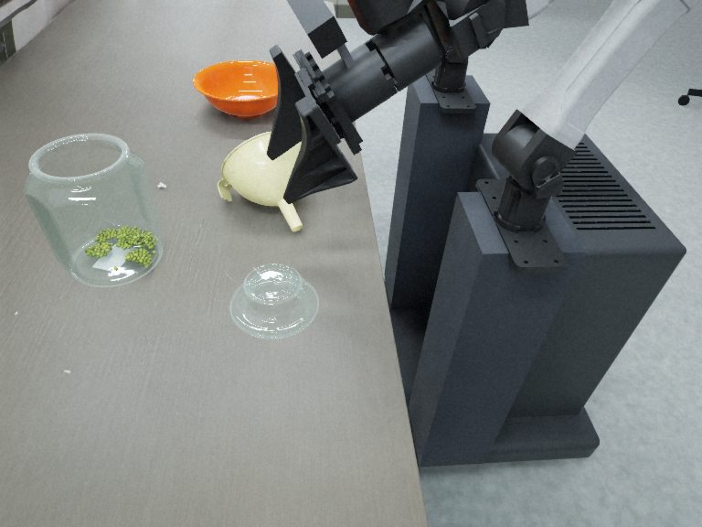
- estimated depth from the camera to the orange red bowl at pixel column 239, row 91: 93.1 cm
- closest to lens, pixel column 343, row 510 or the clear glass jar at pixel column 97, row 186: pixel column 343, row 510
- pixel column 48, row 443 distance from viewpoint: 42.7 cm
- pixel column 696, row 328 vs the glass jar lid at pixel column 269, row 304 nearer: the glass jar lid at pixel column 269, row 304
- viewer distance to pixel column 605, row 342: 96.2 cm
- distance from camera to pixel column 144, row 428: 44.1 cm
